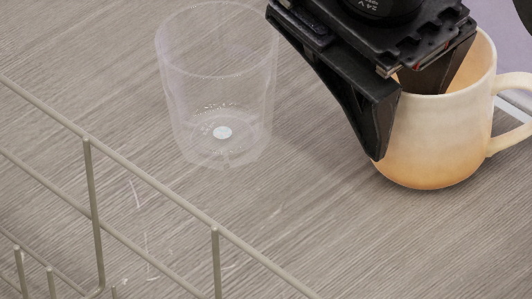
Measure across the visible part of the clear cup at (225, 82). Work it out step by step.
Physical size ≈ 7.6 cm
Opposite edges: (165, 95), (276, 73)
Size in pixels = √((276 − 165)² + (95 − 73)²) = 113 px
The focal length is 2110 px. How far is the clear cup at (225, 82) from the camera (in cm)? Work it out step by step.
Distance = focal length × physical size ÷ size in pixels = 2110 × 7.6 ÷ 113 = 141.9 cm
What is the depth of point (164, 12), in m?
1.58
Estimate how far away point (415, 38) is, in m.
1.31
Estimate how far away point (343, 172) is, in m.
1.44
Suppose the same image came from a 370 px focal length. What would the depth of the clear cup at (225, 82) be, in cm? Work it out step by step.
Distance = focal length × physical size ÷ size in pixels = 370 × 7.6 ÷ 113 = 24.9 cm
